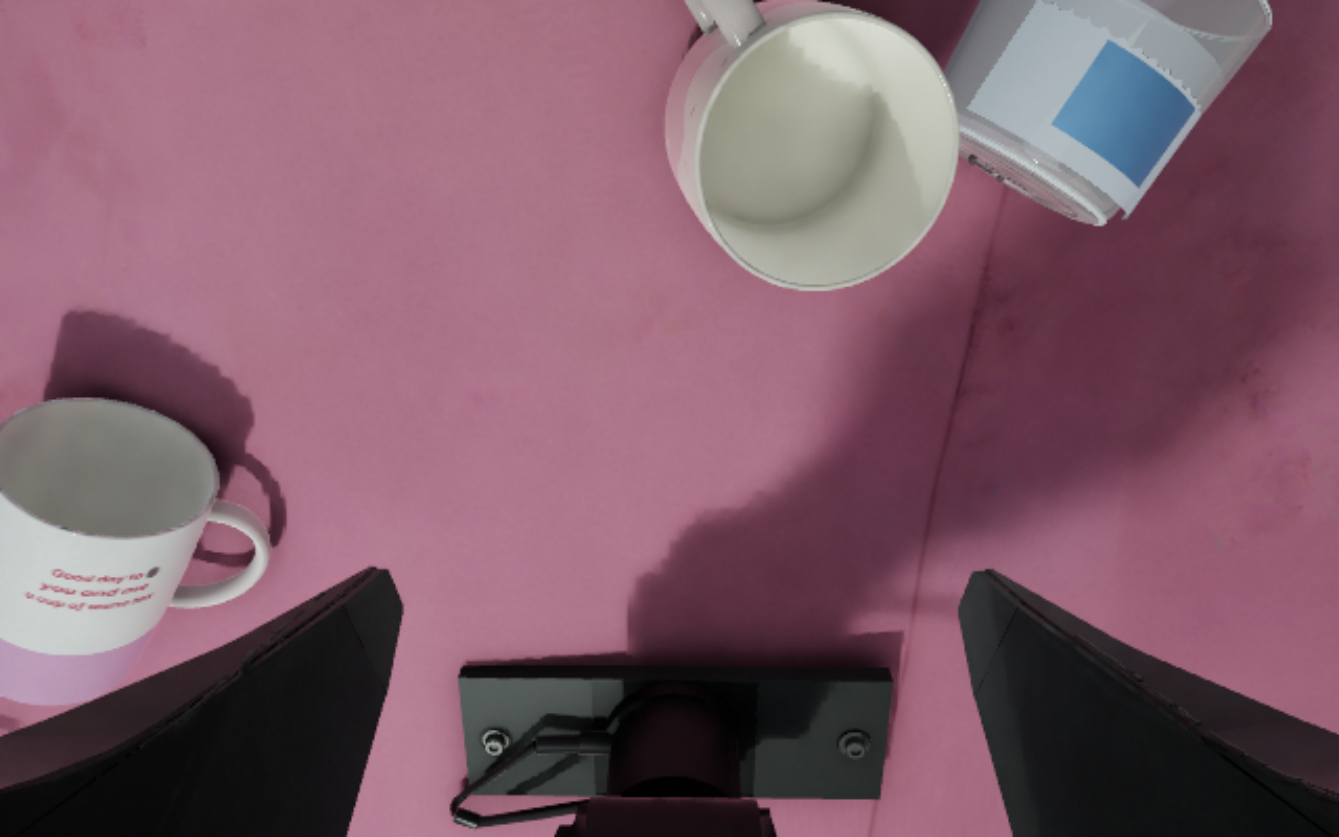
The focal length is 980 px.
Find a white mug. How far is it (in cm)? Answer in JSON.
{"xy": [773, 166], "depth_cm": 38.3}
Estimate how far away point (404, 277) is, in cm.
40.3
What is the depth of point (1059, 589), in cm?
48.4
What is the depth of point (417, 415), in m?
0.423
